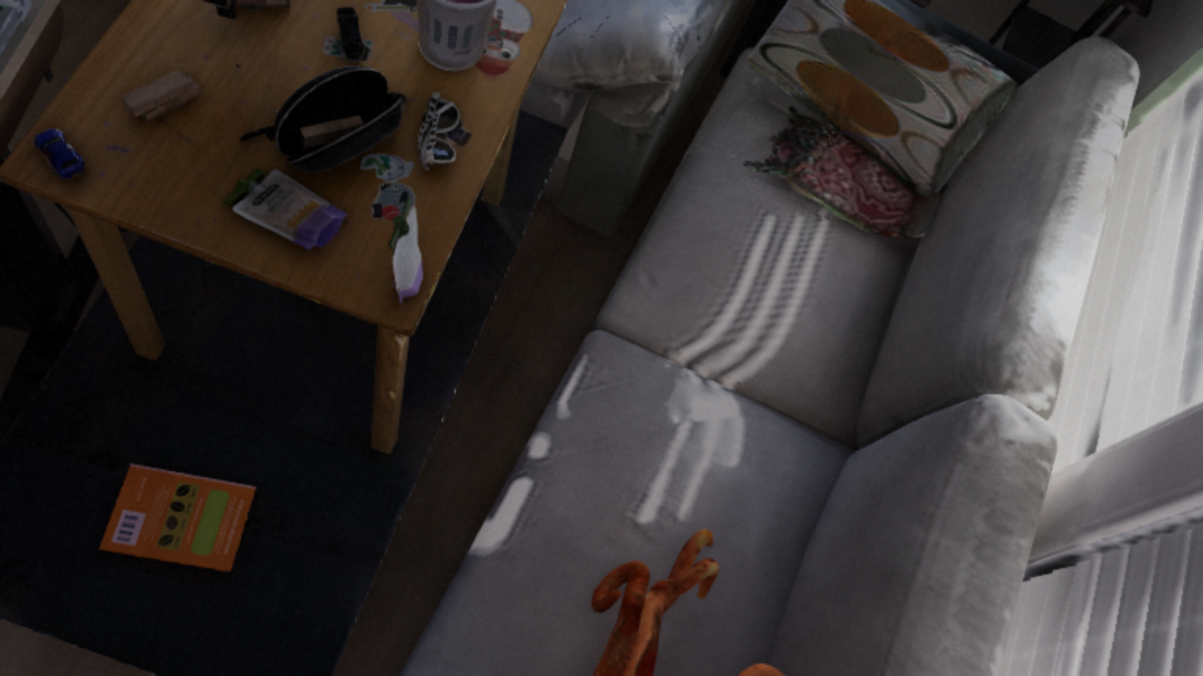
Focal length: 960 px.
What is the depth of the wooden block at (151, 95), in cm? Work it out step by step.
Physical span: about 7.7 cm
Edges: (126, 107), (186, 79)
Span in pixels = sqrt((186 - 126)^2 + (107 - 79)^2) = 66 px
Distance = focal length * physical span / span in pixels = 960 * 7.7 / 66 = 112.0 cm
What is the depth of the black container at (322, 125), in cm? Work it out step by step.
Physical span: about 16.3 cm
Edges: (281, 153), (386, 83)
Span in pixels = sqrt((386 - 281)^2 + (153 - 83)^2) = 126 px
Distance = focal length * physical span / span in pixels = 960 * 16.3 / 126 = 124.2 cm
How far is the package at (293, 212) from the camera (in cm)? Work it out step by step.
Physical span: about 11.4 cm
Edges: (249, 186), (333, 237)
Span in pixels = sqrt((333 - 249)^2 + (237 - 186)^2) = 98 px
Distance = focal length * physical span / span in pixels = 960 * 11.4 / 98 = 111.7 cm
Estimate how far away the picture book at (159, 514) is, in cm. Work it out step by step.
Physical span: about 19.3 cm
Edges: (114, 506), (242, 530)
Span in pixels = sqrt((242 - 114)^2 + (530 - 506)^2) = 130 px
Distance = focal length * physical span / span in pixels = 960 * 19.3 / 130 = 142.5 cm
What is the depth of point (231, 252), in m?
1.119
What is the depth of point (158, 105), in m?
1.162
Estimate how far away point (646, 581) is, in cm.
149.1
